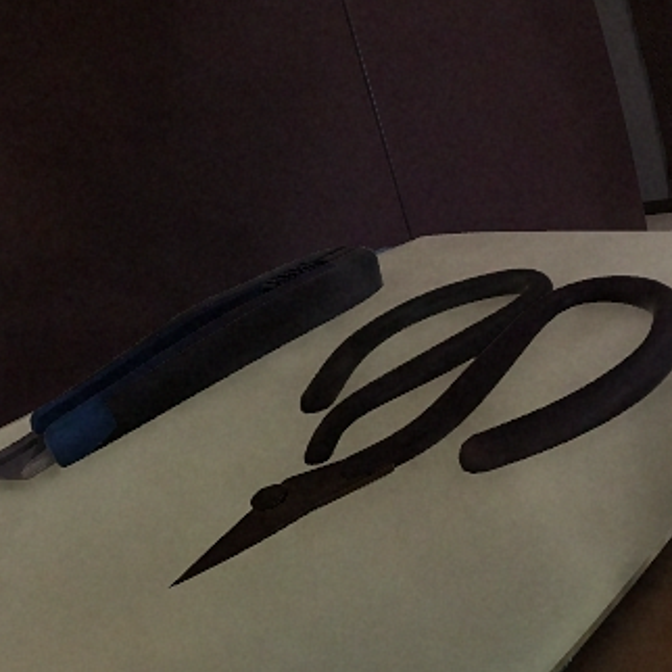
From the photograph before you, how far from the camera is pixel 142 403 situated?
0.166 meters

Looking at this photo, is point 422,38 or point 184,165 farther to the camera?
point 422,38

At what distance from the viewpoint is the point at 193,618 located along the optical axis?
0.085m

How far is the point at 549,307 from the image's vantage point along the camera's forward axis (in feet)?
0.496

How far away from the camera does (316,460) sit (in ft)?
0.394

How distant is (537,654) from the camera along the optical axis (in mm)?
61

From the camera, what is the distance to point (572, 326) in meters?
0.143

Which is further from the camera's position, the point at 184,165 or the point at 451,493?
the point at 184,165

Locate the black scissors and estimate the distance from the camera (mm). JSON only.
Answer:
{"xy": [478, 339], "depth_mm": 145}

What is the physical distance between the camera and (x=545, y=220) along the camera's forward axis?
2.487ft

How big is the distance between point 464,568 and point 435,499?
0.062 feet

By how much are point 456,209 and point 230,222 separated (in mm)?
287

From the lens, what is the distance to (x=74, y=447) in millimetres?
153

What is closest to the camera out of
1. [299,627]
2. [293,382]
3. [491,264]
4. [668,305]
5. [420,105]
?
[299,627]

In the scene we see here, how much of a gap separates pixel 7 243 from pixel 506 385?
0.296m

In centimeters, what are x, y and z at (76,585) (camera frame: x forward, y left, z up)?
(9.9, 5.1, -4.8)

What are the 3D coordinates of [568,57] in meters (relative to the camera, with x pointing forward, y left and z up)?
(0.845, -0.383, 0.466)

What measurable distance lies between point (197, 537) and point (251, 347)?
0.091m
